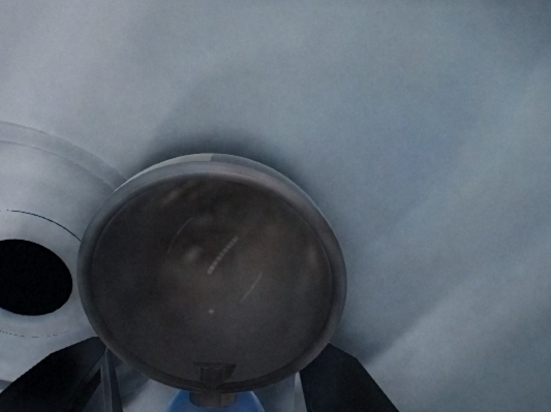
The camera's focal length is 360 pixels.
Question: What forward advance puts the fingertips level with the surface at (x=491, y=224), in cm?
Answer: around 0.7 cm

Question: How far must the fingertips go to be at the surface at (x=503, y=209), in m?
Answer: around 0.069 m

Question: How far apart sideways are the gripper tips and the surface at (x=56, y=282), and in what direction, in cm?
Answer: left: 4.0 cm

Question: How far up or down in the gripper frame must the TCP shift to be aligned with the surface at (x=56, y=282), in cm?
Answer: up: 1.3 cm

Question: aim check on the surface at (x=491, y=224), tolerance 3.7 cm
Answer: no

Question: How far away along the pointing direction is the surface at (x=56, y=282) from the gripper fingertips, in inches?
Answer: around 0.8 in

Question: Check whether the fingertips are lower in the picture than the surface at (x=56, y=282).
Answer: yes

